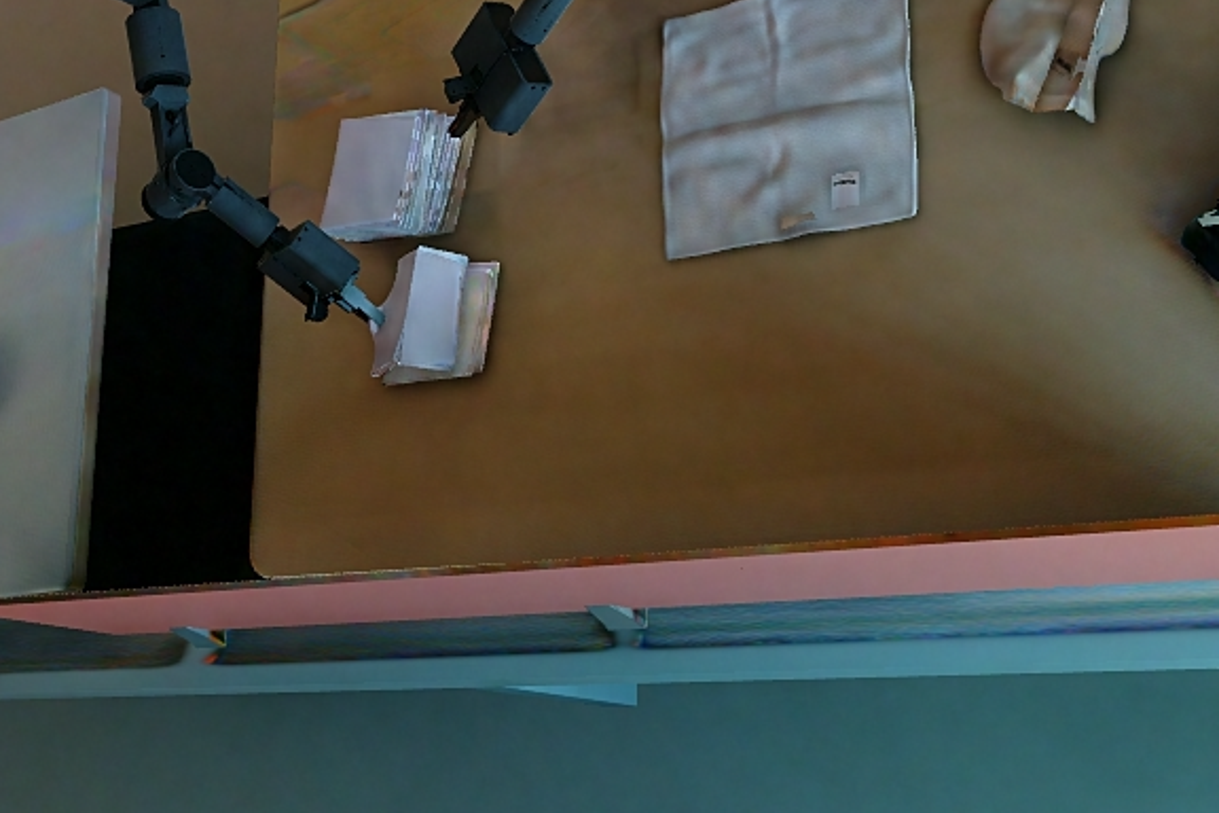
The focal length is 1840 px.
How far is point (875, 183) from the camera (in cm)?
204.0
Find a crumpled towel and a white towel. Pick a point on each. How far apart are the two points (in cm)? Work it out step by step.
Crumpled towel: at (1074, 17), depth ~ 191.9 cm
White towel: at (760, 92), depth ~ 214.9 cm
Offset in the image plane ~ 28.7 cm
Depth offset = 214.9 - 191.9 = 23.0 cm
Distance = sqrt(offset in the image plane**2 + depth offset**2) = sqrt(28.7**2 + 23.0**2) = 36.8 cm
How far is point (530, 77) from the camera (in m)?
2.156
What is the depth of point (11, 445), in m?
2.719
